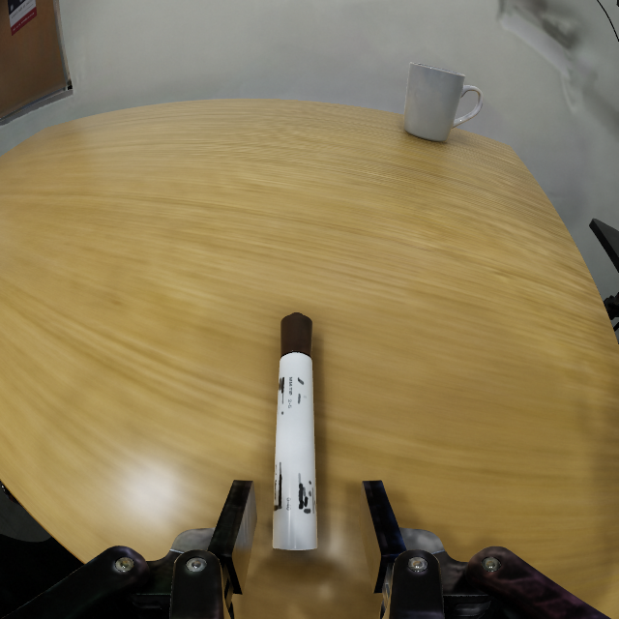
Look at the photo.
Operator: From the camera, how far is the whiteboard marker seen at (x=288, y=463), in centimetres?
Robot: 11.5cm
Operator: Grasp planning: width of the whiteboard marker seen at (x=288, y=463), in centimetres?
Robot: 1.7cm
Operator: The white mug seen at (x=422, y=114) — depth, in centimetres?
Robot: 38.8cm
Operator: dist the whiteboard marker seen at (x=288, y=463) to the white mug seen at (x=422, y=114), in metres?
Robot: 0.488m
